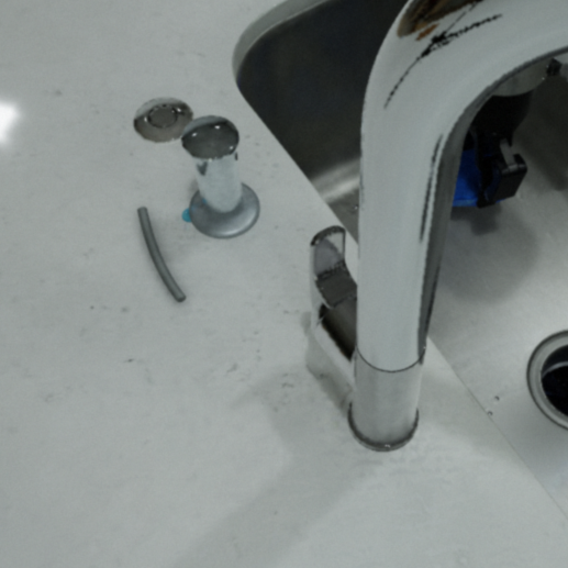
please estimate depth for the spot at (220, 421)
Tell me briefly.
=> The camera sees the spot at (220, 421) at a depth of 528 mm.
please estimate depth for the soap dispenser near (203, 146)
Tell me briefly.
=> The camera sees the soap dispenser near (203, 146) at a depth of 544 mm.
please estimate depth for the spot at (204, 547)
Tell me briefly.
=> The camera sees the spot at (204, 547) at a depth of 484 mm.
